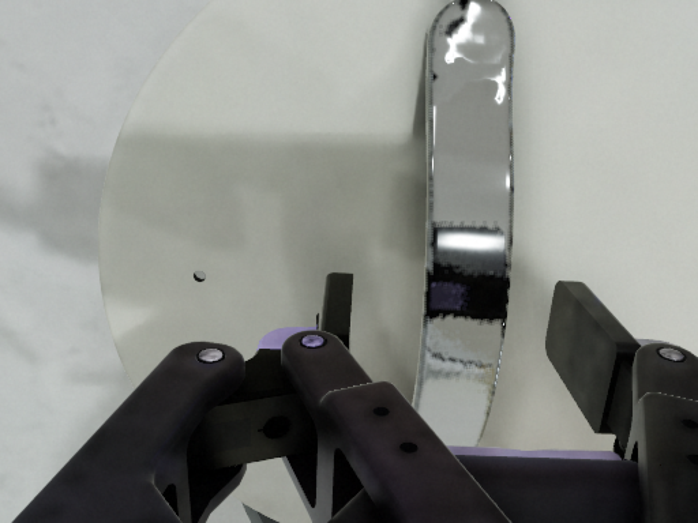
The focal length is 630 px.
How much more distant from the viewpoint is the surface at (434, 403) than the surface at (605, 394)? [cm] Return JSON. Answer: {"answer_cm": 4.0}
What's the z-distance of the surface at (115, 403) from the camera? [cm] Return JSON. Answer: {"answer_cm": 33.6}
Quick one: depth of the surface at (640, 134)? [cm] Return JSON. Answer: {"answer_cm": 17.7}
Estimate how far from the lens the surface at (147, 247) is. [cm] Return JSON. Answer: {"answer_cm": 18.8}
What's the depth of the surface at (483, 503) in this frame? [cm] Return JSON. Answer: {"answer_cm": 7.6}
